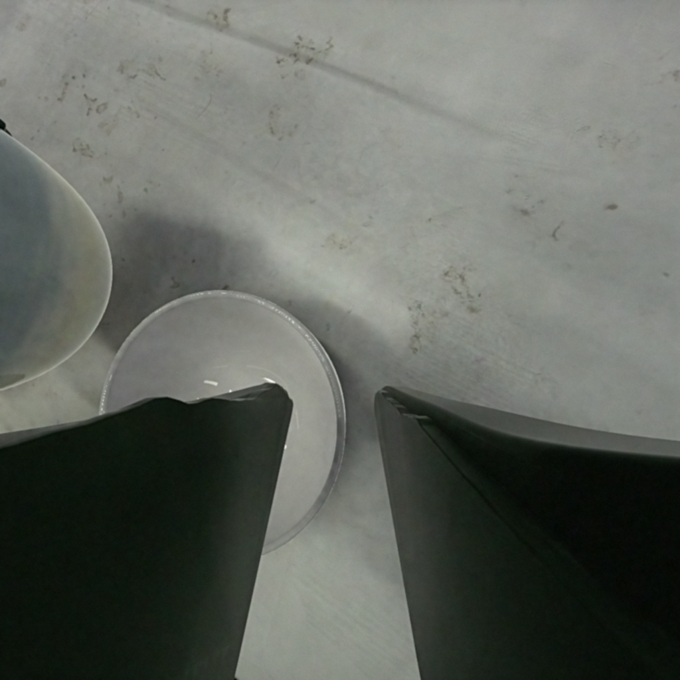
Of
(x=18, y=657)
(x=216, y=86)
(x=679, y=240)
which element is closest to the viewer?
(x=18, y=657)

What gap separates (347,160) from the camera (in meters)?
0.162

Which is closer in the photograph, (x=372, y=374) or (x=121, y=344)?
(x=372, y=374)

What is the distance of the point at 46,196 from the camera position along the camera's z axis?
9.5 centimetres

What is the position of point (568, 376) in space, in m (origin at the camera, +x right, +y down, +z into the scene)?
(0.119, 0.019, 0.137)

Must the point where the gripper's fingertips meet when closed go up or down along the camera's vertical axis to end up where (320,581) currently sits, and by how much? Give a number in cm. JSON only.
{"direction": "down", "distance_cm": 12.5}

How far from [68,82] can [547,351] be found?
376 mm

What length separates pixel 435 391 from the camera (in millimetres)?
147

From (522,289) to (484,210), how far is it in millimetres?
49

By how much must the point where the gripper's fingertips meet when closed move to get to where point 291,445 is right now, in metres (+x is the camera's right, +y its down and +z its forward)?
(-0.024, 0.044, 0.058)

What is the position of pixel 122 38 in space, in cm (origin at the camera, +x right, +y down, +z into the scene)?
(-15.8, -22.0, 19.2)

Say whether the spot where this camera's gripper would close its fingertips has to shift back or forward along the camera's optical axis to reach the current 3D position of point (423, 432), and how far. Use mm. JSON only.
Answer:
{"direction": "back", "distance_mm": 44}

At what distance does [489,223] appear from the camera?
0.147m

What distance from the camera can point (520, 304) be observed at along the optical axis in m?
0.143

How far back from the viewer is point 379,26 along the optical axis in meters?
0.162

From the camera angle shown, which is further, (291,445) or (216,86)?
(216,86)

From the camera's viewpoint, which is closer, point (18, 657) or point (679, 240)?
point (18, 657)

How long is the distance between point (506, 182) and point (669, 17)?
114 millimetres

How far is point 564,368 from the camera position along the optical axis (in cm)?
13.8

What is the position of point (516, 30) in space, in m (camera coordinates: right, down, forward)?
(0.100, -0.175, 0.150)

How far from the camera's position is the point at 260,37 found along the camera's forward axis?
0.574ft

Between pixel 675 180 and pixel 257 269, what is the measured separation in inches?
8.97

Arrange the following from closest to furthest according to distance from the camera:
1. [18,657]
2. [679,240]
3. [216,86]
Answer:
1. [18,657]
2. [679,240]
3. [216,86]

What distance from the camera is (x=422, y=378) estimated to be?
0.487 feet

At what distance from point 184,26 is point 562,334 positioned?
316 millimetres

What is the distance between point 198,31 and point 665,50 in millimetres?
278

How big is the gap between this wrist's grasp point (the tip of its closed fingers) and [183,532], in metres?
0.057
